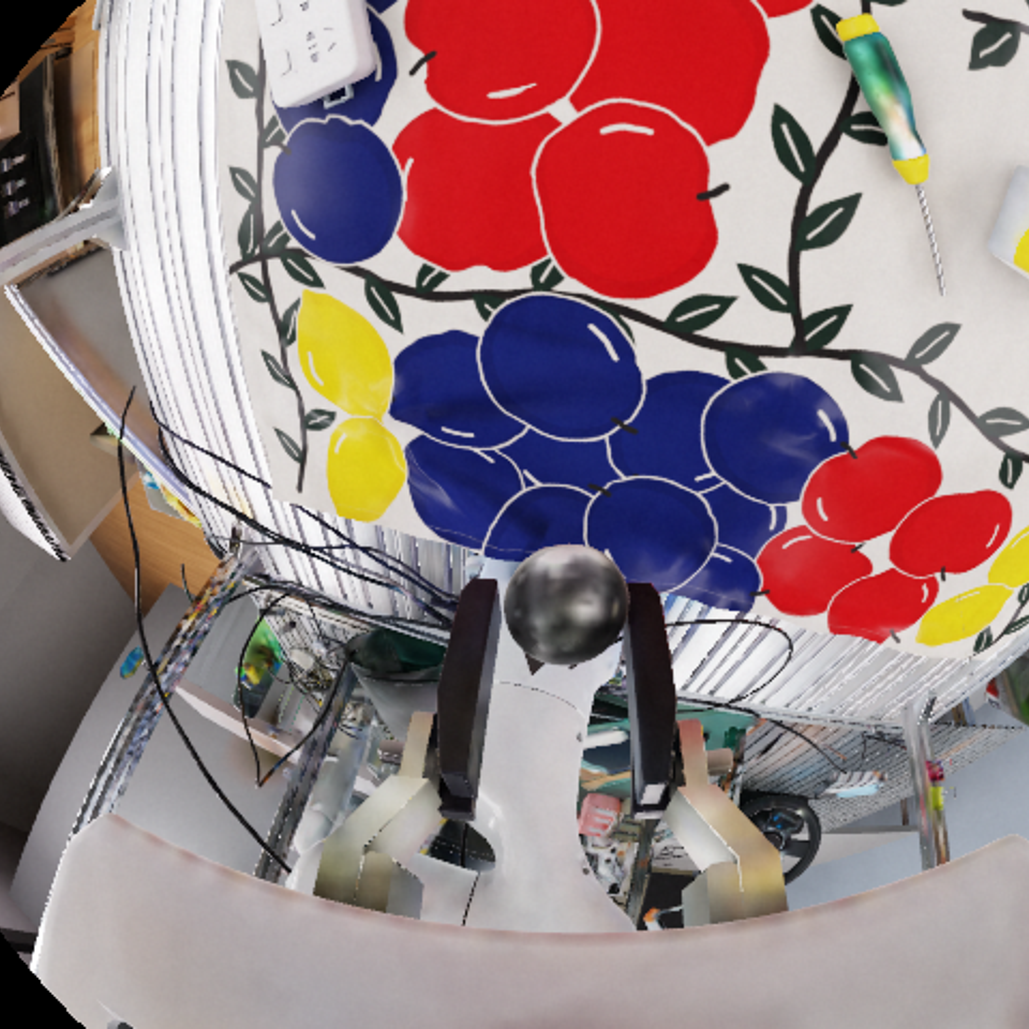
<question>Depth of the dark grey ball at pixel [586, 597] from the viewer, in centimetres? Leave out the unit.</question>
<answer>11.1</answer>
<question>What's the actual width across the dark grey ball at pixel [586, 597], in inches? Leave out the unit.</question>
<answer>1.2</answer>
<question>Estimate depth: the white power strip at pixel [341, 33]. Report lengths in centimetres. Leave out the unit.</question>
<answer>16.4</answer>
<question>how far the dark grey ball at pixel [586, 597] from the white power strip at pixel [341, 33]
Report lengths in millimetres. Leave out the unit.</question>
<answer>338</answer>
